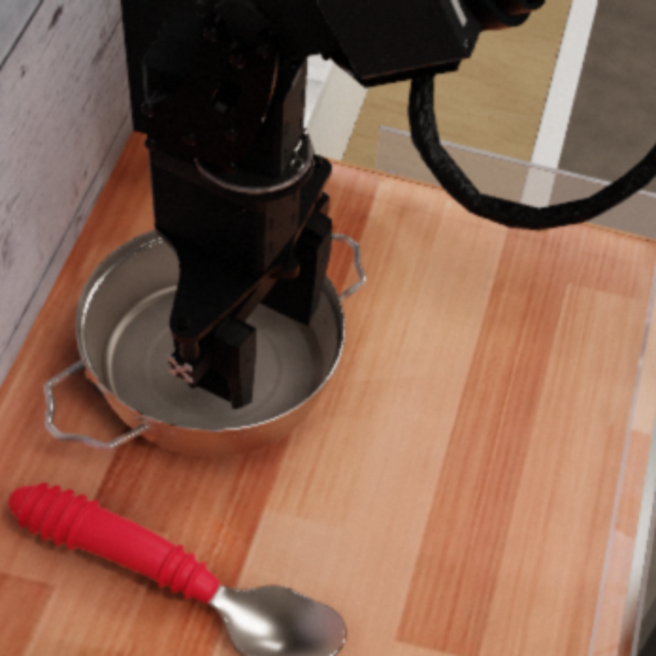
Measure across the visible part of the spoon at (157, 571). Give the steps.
Real span: about 13.7 cm
Edges: (7, 501), (335, 654)
Span in the image = sqrt((335 - 7)^2 + (654 - 501)^2) = 362 px
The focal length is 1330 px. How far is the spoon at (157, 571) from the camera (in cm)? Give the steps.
Depth = focal length * real span / span in the image = 1330 * 13.7 / 362 = 50.3 cm
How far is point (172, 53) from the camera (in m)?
0.42
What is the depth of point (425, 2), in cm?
34.2
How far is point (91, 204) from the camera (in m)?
0.60
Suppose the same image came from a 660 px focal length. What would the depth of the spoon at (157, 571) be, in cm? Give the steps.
Depth = focal length * real span / span in the image = 660 * 13.7 / 362 = 25.0 cm
